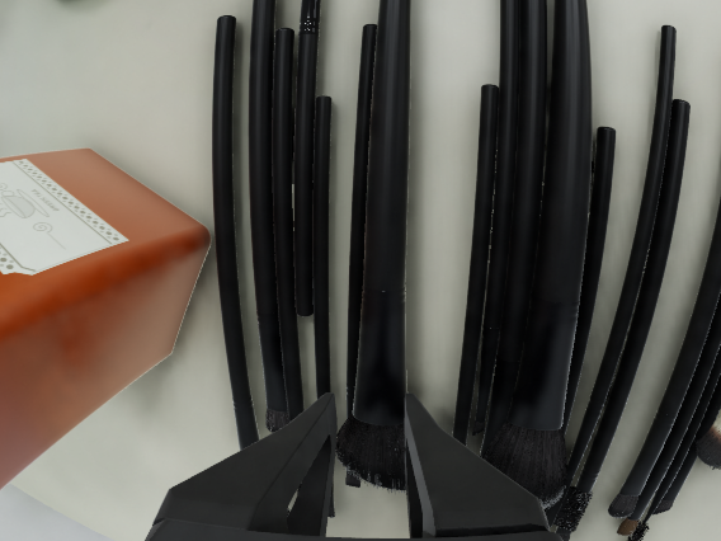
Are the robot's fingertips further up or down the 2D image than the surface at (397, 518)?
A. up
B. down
A.
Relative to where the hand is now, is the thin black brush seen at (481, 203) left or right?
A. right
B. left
A.
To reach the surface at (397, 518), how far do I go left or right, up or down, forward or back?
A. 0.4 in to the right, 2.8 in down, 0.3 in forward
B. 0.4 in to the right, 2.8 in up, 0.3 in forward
A.
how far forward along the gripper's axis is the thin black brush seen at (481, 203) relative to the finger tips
0.5 in
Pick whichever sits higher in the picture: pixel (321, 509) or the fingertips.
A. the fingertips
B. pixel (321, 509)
A.
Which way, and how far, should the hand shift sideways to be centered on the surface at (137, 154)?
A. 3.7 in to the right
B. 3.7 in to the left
B.
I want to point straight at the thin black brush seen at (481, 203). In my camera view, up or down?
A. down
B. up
B.
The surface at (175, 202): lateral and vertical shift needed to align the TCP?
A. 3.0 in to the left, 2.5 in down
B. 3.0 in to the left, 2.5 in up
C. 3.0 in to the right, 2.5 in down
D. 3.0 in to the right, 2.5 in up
B.
